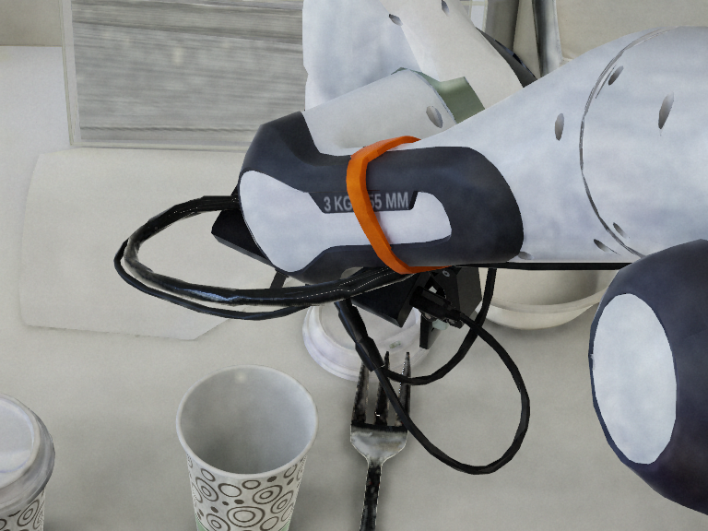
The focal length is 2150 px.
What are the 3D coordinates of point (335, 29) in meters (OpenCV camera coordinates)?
(-0.011, -0.135, 1.222)

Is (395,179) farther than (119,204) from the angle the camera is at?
No

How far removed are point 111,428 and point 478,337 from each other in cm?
26.8

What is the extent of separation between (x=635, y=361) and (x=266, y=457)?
1.957 feet

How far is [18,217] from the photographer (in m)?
1.580

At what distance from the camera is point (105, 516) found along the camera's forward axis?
1406mm

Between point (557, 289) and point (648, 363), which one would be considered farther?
point (557, 289)

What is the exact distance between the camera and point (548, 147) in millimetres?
993

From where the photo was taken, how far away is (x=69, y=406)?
57.70 inches

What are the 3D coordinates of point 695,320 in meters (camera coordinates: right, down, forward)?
(0.129, 0.021, 0.814)

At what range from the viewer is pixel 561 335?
1524 mm

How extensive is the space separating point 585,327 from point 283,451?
0.268m

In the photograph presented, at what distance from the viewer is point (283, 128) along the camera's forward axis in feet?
3.853

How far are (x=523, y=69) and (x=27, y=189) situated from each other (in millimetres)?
508

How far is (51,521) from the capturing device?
4.601 feet

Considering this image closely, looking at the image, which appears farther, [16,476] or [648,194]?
[16,476]

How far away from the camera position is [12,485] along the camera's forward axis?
1268mm
